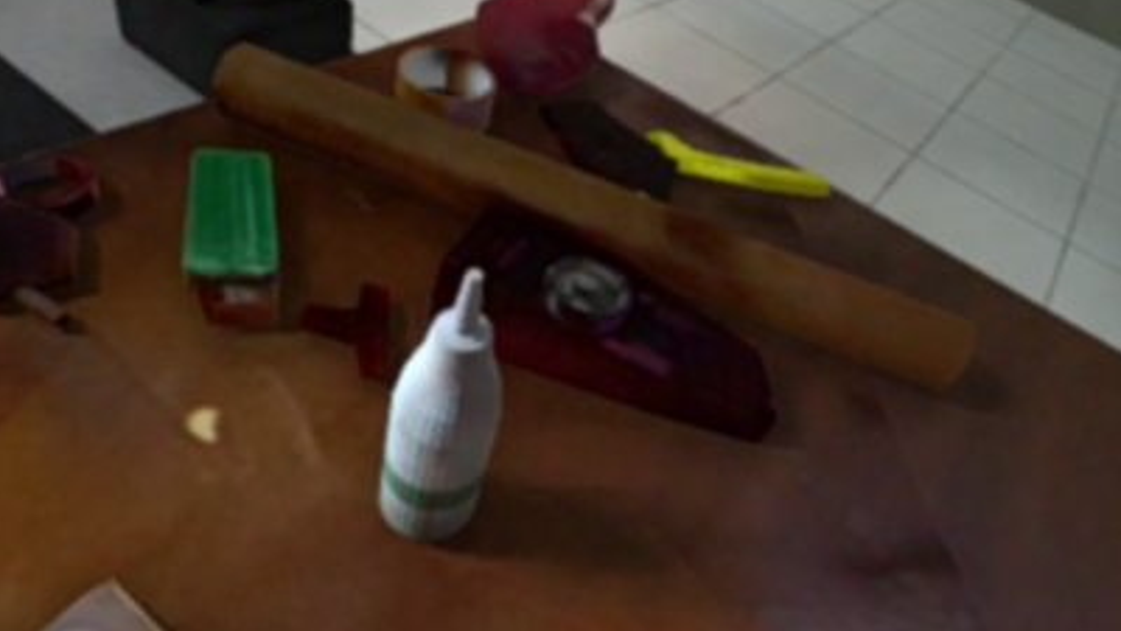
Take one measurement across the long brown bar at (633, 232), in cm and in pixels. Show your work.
Real size ≈ 29.3 cm
Opposite edges: (216, 73), (969, 361)
Size in pixels = √((969 - 216)² + (361 - 73)²) = 806 px
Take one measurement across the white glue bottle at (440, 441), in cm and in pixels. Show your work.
Real size ≈ 2.4 cm
Opposite edges: (387, 432), (489, 450)
Size in pixels = √((489 - 387)² + (450 - 432)²) = 104 px
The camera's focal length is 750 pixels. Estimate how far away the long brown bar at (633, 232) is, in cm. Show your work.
Depth = focal length × real size / size in pixels = 750 × 29.3 / 806 = 27.3 cm
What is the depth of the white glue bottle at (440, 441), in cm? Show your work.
Depth = focal length × real size / size in pixels = 750 × 2.4 / 104 = 17.3 cm
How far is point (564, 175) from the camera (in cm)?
27.6
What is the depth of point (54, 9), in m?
0.67
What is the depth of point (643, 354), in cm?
24.4
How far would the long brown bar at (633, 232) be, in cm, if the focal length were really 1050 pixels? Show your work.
Depth = focal length × real size / size in pixels = 1050 × 29.3 / 806 = 38.2 cm
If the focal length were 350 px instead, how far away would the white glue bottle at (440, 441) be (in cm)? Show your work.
Depth = focal length × real size / size in pixels = 350 × 2.4 / 104 = 8.1 cm
